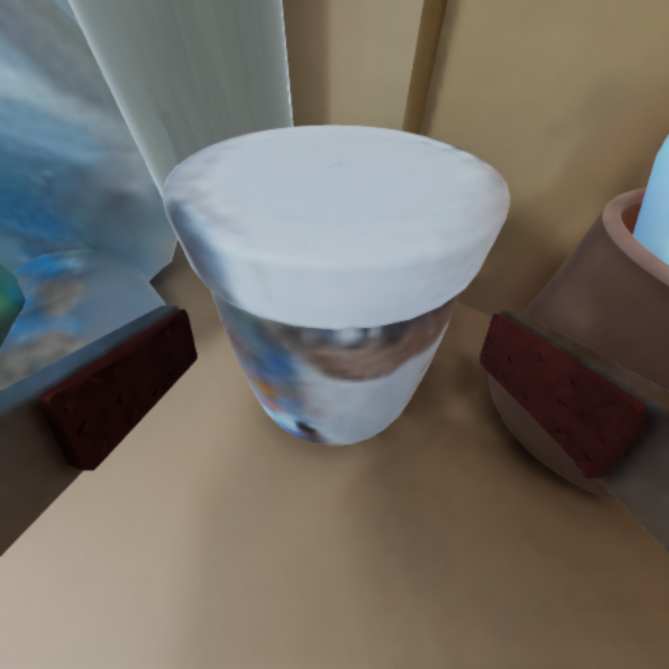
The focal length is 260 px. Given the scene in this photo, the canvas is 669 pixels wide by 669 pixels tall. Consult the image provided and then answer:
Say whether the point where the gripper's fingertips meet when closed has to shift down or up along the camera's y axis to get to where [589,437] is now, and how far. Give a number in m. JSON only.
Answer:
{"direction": "down", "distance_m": 0.017}

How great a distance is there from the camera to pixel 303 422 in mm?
96

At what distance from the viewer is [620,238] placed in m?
0.073

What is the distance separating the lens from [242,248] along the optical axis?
1.73 inches

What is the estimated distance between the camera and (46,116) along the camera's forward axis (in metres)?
0.123

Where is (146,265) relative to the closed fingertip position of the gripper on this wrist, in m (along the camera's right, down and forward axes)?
(-0.134, -0.049, 0.107)

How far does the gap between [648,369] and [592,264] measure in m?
0.033

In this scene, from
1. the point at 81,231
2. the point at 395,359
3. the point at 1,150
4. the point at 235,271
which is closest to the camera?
the point at 235,271

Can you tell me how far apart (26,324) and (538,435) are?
238 mm

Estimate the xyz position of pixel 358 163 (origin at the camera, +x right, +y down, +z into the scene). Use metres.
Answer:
(0.006, -0.044, 0.068)

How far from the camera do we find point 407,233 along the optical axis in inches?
1.84

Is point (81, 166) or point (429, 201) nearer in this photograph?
point (429, 201)

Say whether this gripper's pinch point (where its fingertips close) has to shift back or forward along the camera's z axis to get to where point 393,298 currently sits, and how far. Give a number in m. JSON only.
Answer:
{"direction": "back", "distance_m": 0.030}

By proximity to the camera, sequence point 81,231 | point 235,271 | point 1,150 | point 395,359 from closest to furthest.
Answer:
point 235,271
point 395,359
point 1,150
point 81,231

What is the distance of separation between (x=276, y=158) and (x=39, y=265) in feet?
0.592

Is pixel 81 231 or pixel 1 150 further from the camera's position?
pixel 81 231

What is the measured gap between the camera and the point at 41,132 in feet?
0.410

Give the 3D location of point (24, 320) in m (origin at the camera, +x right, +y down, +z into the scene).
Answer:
(-0.152, -0.007, 0.128)

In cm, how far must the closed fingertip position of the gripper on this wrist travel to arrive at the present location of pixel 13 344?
15.6

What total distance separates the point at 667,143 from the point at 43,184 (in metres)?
0.263

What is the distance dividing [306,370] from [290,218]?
1.42 inches

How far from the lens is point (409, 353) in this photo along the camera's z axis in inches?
2.75

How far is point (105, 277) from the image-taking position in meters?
0.149

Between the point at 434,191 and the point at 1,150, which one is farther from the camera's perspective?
the point at 1,150

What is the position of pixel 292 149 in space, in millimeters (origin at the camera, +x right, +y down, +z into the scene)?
(-12, -53, 75)

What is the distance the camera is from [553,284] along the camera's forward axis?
10.1cm

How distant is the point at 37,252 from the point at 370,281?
232 millimetres
